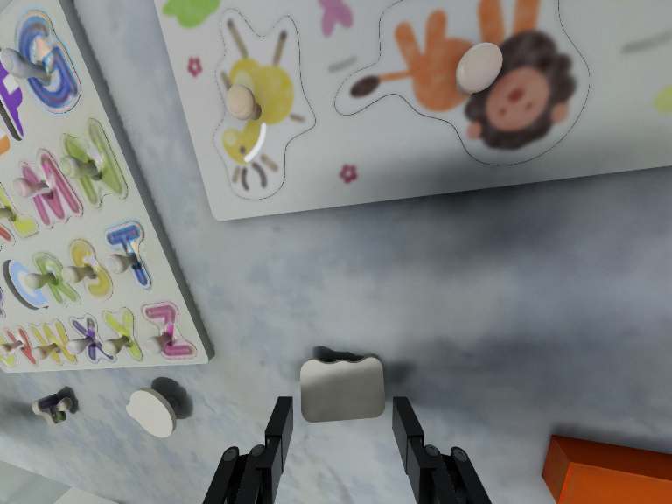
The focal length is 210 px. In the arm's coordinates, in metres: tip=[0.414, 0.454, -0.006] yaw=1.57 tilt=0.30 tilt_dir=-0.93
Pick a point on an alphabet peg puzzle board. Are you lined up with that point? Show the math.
Alphabet peg puzzle board: at (96, 102)
Where the gripper would land: (346, 405)
Gap right in the image ≈ -0.142 m
Gap up in the image ≈ 0.158 m
Image right, in the arm's axes = (cos(yaw), sin(yaw)) = (cos(1.57), sin(1.57)) = (0.001, 1.000)
Image up, in the arm's axes = (-sin(yaw), cos(yaw)) = (-1.000, 0.001)
Move = gap right × image right + gap up × image up = -0.142 × (0.001, 1.000) + 0.158 × (-1.000, 0.001) = (-0.158, -0.142) m
New position = tip + move = (0.414, 0.454) + (-0.158, -0.142) = (0.256, 0.312) m
Length of the move = √((-0.158)² + (-0.142)²) = 0.212 m
Lined up (within 0.02 m)? 0.212 ≥ 0.02, so no
